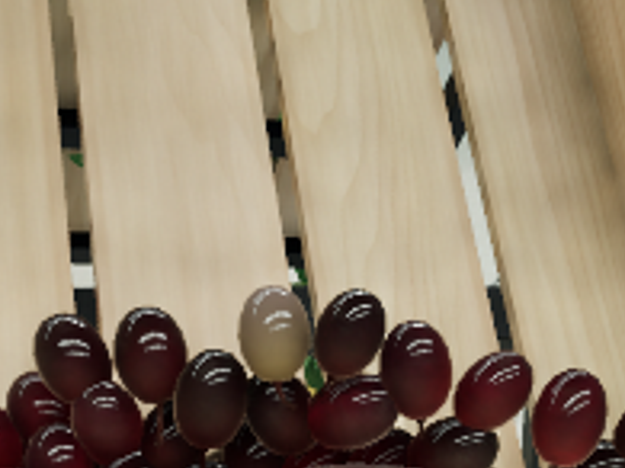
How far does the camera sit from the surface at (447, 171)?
584mm.
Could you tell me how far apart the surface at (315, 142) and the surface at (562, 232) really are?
101mm.
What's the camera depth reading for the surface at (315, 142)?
576mm.
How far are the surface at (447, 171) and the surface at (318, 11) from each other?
84mm.
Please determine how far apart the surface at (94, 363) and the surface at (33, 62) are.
161mm.
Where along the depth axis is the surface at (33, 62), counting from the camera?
565mm.
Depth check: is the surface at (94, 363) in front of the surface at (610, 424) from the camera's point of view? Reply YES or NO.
YES.
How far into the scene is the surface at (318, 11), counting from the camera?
611mm.
